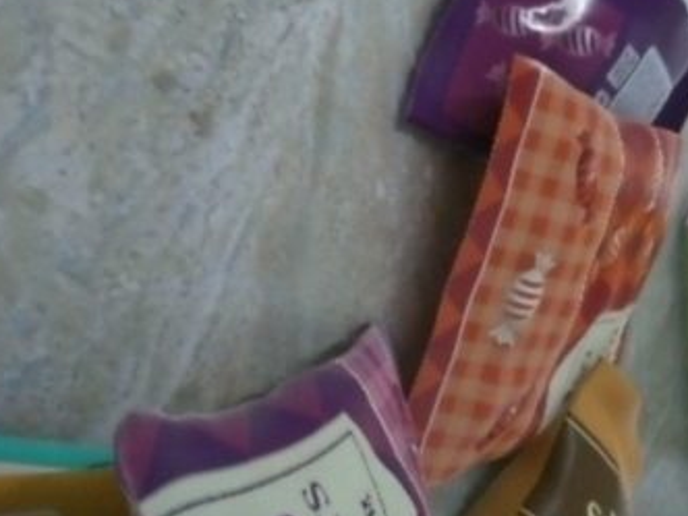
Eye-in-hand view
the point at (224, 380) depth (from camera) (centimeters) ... 20
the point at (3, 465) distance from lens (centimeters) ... 14
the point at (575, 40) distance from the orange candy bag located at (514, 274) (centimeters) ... 7
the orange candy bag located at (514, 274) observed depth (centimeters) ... 25
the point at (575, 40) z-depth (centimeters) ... 24
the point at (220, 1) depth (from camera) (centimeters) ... 17
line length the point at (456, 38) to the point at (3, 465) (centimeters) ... 17
